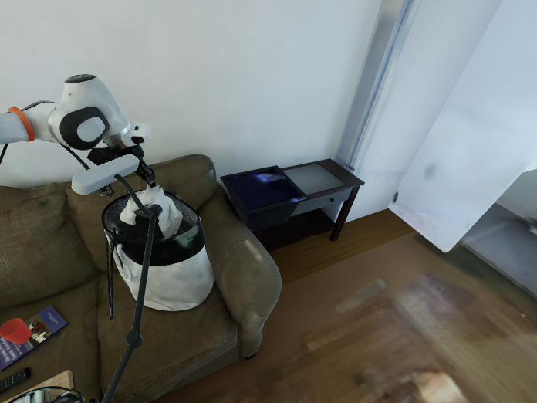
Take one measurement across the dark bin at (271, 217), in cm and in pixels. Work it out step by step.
True span ≈ 34.6 cm
Edges: (258, 169), (275, 224)
Span in the image = √((275 − 258)² + (224 − 169)²) = 58 px
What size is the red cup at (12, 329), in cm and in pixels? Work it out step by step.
True span ≈ 10.3 cm
Edges: (5, 322), (24, 341)
Span in the image = √((24 − 5)² + (341 − 322)²) = 27 px
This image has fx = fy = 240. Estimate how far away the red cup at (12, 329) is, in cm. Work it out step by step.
Distance = focal length × true span ÷ span in the image = 240 × 10.3 ÷ 27 = 91.6 cm
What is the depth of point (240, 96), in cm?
139.3
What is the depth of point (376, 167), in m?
2.032
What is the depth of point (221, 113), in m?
1.410
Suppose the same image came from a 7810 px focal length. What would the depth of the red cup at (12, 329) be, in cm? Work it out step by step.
Distance = focal length × true span ÷ span in the image = 7810 × 10.3 ÷ 27 = 2979.4 cm
